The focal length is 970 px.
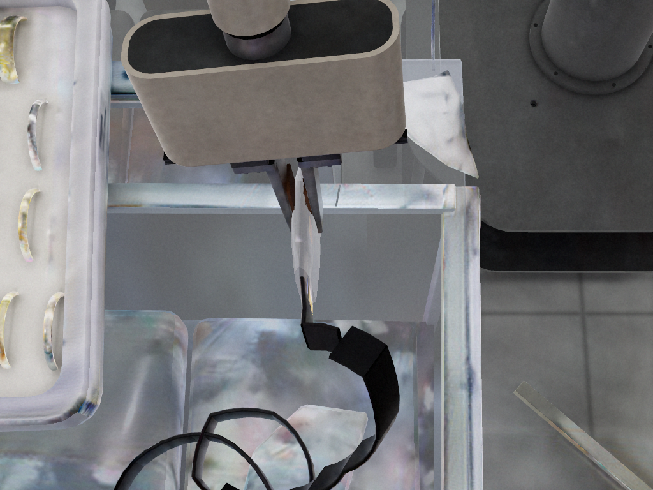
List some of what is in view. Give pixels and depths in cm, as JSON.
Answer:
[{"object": "dark belt", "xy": [379, 385], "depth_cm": 60.9}, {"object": "grey metal bar", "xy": [596, 455], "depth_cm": 165.5}, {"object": "white crumpled cloth", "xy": [446, 131], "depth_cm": 87.3}, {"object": "gold bangle", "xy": [24, 238], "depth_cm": 79.3}]

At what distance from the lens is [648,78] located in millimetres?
1496

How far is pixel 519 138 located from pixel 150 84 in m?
1.025

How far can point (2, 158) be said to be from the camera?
0.838 meters

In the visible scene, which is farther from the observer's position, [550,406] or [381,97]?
[550,406]

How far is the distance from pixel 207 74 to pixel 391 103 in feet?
0.346

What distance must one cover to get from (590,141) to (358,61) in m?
1.029

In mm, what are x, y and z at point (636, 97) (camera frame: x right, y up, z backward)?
(475, 225, -1486)

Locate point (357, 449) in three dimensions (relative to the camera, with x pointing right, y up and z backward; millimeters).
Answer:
(21, -140, -666)

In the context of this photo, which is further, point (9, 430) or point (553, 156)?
point (553, 156)

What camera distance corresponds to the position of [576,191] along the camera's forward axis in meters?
1.443

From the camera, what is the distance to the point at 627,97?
1.487 meters

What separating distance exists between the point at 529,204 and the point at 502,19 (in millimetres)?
313

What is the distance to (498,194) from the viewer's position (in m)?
1.446

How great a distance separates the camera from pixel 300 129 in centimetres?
56.1

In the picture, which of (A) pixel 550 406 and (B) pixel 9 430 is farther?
(A) pixel 550 406

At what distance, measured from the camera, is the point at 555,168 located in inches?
57.31

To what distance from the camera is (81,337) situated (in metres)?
0.759
